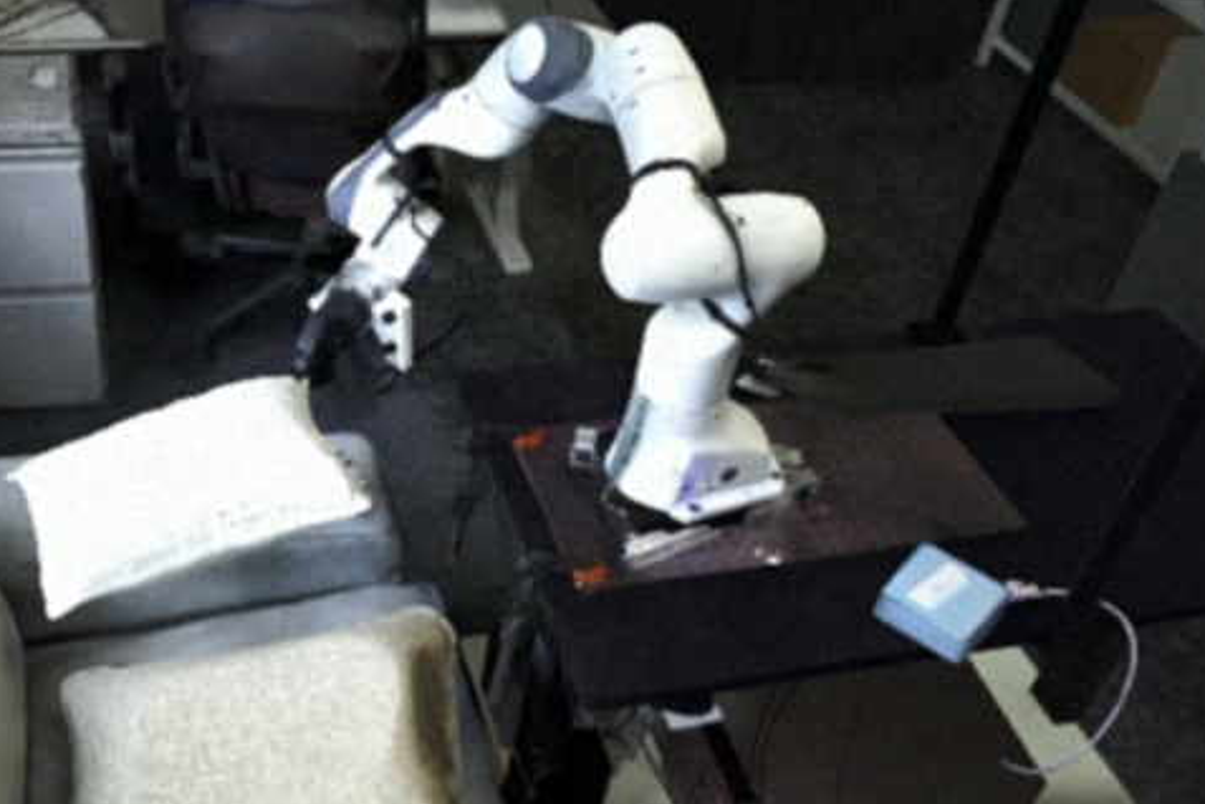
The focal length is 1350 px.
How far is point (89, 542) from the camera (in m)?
1.638
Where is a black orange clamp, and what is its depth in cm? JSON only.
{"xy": [592, 570], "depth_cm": 161.4}
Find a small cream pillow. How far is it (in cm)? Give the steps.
Location: (107, 514)
Opposite edges: (38, 538), (322, 438)
Apparent span = sqrt((322 - 38)**2 + (538 - 438)**2) = 301 px
Physical span ~ 37.4 cm
Depth = focal length * physical span / apparent span = 1350 * 37.4 / 301 = 167.7 cm
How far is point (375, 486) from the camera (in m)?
2.107
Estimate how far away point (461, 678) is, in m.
1.960
